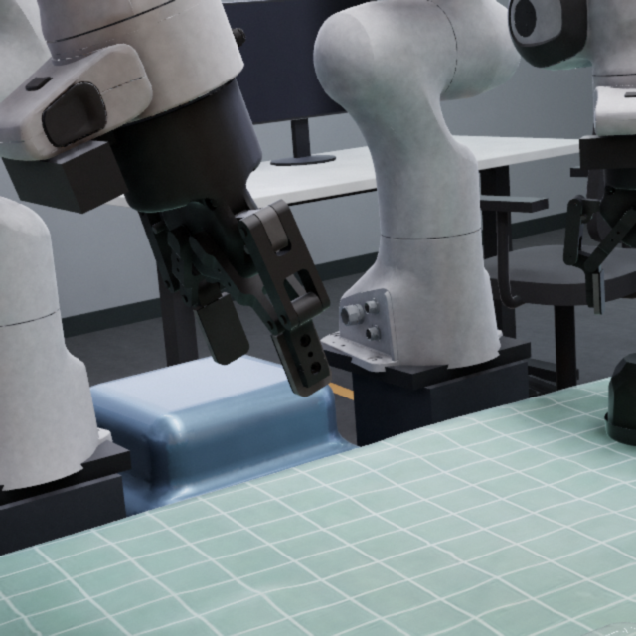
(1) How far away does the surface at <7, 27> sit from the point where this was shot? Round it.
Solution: 1.1 meters
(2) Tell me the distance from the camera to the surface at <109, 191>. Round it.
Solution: 0.6 meters
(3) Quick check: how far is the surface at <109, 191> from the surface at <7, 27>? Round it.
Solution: 0.5 meters
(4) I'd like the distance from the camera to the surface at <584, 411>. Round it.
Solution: 1.2 meters
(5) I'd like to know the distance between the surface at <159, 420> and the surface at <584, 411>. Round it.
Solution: 0.4 meters
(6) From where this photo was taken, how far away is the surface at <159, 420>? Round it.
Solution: 1.3 meters
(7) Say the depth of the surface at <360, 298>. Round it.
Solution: 1.4 meters
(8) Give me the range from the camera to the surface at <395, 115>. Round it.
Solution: 1.3 meters
